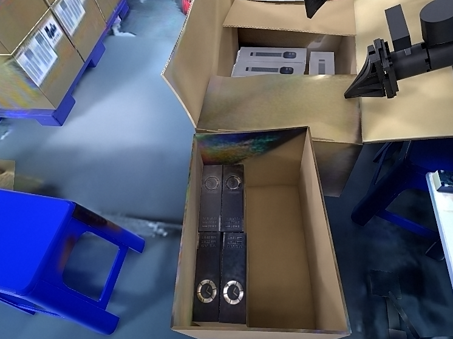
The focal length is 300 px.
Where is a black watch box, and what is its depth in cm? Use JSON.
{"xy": [235, 288], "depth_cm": 52.1}
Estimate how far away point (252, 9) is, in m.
0.90
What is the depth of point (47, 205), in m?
0.86
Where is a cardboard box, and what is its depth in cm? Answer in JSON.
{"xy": [309, 315], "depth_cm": 59.5}
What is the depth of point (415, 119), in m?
0.59
